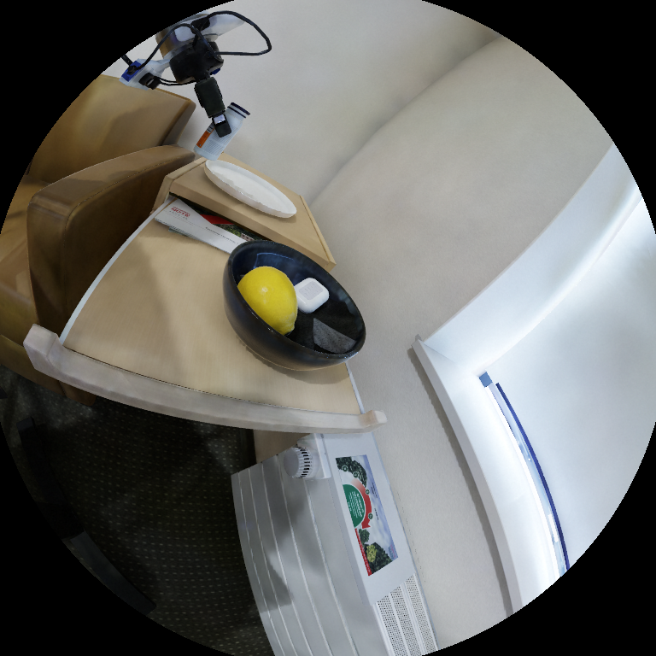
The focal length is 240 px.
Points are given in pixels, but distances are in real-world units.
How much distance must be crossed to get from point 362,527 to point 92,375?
1.204 feet

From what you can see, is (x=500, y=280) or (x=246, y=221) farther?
(x=246, y=221)

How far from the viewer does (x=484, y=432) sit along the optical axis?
33.8 centimetres

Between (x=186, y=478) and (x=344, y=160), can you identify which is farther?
(x=344, y=160)

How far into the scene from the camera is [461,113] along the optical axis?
1.459 feet

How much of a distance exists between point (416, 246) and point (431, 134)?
18.71 inches

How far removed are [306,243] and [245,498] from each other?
24.69 inches

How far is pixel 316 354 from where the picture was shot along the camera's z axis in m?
0.204

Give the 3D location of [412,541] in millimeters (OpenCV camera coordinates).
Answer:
(143, 365, 264)

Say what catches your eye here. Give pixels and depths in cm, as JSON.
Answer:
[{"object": "white plate", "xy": [257, 195], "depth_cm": 48.0}, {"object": "small white case", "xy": [310, 292], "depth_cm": 31.4}, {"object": "dark bowl", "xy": [278, 255], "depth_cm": 31.3}, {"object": "white booklet", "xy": [201, 228], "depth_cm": 31.1}]

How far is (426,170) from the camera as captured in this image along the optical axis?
0.512 meters

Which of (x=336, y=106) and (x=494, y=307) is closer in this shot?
(x=494, y=307)

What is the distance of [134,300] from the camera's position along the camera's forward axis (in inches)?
6.76

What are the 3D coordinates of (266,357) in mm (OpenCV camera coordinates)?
(-60, 29, 221)

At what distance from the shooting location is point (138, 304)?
6.82 inches

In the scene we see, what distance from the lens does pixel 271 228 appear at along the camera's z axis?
1.336 ft

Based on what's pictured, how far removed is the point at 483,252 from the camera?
34.7 cm

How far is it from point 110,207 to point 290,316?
0.396 m
